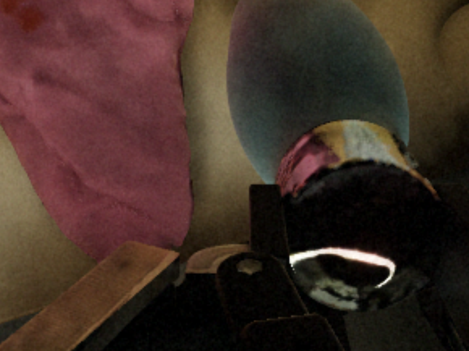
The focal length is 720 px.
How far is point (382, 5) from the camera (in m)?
0.426
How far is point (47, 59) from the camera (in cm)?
38.2
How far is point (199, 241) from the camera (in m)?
0.481
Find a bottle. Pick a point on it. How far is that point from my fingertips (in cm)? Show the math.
Where the fingertips would meet: pixel (355, 220), depth ≈ 17.0 cm
Bottle: pixel (312, 81), depth ≈ 20.8 cm
Ahead = object depth − fingertip depth = 20.8 − 17.0 = 3.8 cm
Right of the fingertips ≈ -0.7 cm
Down from the fingertips ≈ -3.5 cm
Straight-line distance = √(ahead² + right² + down²) = √(3.8² + (-0.7)² + (-3.5)²) = 5.2 cm
